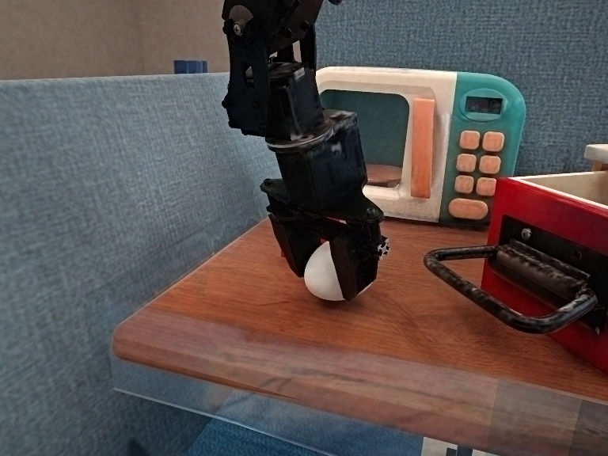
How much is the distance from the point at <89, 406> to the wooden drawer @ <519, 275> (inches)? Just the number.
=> 12.2
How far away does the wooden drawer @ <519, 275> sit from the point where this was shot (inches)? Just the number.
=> 11.6
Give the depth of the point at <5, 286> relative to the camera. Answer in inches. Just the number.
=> 11.6
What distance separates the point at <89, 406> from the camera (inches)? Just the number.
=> 13.7
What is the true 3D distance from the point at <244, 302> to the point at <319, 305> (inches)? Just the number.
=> 2.0
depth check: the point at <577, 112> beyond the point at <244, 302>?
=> yep
